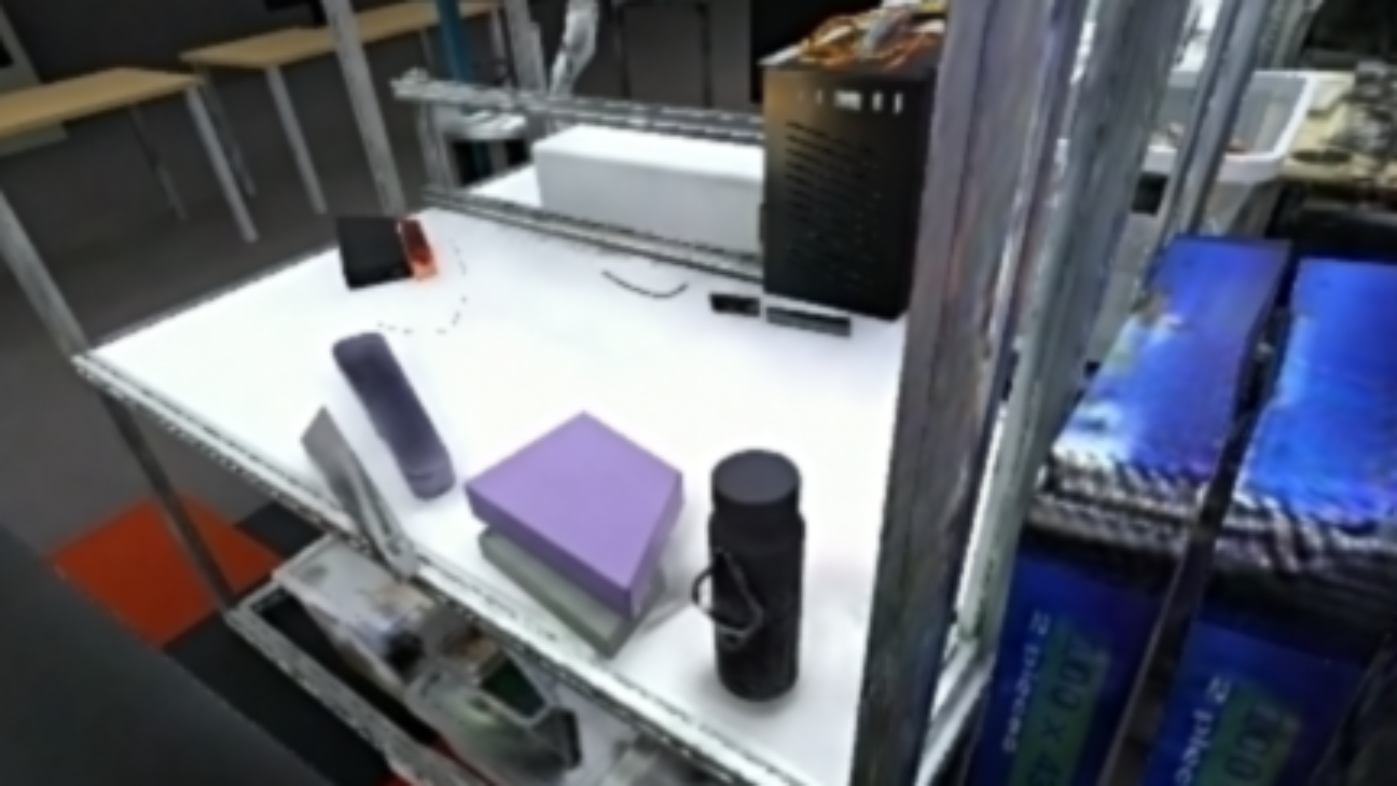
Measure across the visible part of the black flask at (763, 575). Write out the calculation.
Physical size ≈ 8.3 cm
Endpoints: (698, 573), (801, 577)
Size in the image = √((801 - 698)² + (577 - 573)²) = 103 px
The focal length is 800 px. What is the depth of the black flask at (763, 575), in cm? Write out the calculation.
Depth = focal length × physical size / size in the image = 800 × 8.3 / 103 = 64.5 cm
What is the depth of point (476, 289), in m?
1.50
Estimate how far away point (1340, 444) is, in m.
0.52
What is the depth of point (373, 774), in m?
1.56
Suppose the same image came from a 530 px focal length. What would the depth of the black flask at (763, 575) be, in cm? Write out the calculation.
Depth = focal length × physical size / size in the image = 530 × 8.3 / 103 = 42.7 cm
